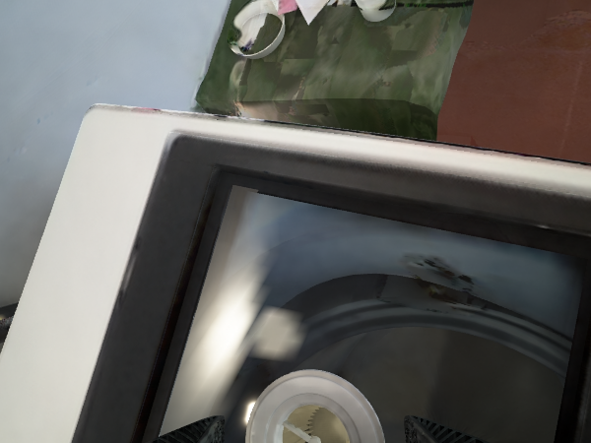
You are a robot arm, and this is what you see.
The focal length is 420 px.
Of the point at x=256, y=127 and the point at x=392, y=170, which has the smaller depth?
the point at x=392, y=170
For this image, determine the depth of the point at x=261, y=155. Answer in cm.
around 26.2 cm
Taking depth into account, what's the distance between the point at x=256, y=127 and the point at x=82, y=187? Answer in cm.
around 14.5 cm
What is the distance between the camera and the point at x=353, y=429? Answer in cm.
around 18.1 cm
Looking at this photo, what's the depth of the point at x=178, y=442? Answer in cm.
around 15.3 cm
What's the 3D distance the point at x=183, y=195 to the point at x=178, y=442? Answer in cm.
around 16.0 cm
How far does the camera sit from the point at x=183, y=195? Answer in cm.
around 27.7 cm
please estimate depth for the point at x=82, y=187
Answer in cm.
around 31.5 cm
